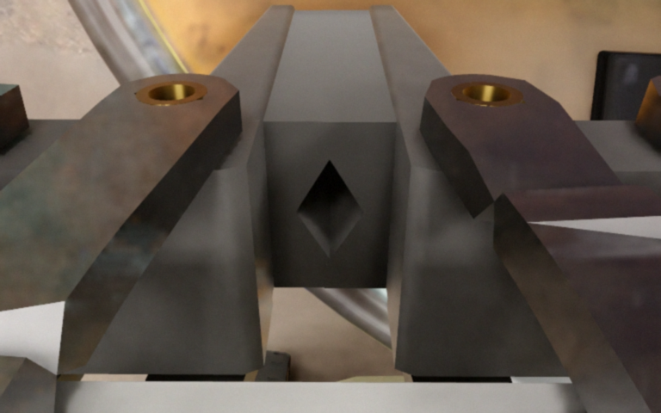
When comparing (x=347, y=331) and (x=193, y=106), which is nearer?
(x=193, y=106)

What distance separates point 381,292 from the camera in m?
0.115

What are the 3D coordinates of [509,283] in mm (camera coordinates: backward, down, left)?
(-51, 7, -16)

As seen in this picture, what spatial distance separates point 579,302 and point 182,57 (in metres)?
0.105

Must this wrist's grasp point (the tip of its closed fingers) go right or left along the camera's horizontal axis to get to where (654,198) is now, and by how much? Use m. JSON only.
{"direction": "right", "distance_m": 0.018}

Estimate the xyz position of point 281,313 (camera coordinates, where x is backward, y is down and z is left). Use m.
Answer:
(-0.684, 0.130, 0.060)

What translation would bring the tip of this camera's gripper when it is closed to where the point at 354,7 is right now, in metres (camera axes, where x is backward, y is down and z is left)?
(-0.007, -0.015, -0.005)

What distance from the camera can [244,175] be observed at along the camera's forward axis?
0.047 metres

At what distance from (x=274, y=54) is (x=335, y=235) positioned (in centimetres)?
2.6

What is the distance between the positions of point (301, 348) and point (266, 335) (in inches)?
25.62

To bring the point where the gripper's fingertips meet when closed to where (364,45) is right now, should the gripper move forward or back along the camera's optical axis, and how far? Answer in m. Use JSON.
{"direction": "back", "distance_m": 0.025}

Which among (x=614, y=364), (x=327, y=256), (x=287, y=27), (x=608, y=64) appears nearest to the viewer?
(x=614, y=364)

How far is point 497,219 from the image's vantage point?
0.034m

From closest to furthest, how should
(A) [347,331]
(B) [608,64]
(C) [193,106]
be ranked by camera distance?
(C) [193,106] < (B) [608,64] < (A) [347,331]

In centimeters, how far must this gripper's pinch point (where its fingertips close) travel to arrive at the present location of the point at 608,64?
5.5

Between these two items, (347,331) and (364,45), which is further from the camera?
(347,331)

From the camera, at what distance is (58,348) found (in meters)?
0.024

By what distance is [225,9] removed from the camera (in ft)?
0.374

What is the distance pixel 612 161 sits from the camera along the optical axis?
47 mm

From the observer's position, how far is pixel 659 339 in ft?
0.075

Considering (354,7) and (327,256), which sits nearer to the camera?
(327,256)

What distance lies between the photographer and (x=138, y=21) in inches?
4.28

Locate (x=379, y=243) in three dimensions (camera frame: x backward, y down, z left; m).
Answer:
(-0.065, 0.004, -0.006)

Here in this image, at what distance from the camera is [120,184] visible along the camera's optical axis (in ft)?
0.112

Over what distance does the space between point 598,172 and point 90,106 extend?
0.689 metres

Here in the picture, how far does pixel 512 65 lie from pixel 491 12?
1.2 cm

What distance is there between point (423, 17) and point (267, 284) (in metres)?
0.075
